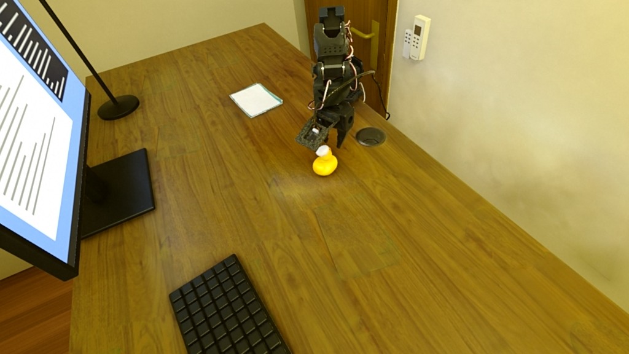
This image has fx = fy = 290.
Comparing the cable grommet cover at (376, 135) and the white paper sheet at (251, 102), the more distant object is the white paper sheet.
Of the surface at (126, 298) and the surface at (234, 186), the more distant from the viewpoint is the surface at (234, 186).
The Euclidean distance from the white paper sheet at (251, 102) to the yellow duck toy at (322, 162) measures 0.354 meters.
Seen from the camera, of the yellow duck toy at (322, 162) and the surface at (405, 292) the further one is the yellow duck toy at (322, 162).
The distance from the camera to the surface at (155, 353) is 0.422 meters.
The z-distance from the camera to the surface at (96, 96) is 0.961 meters.
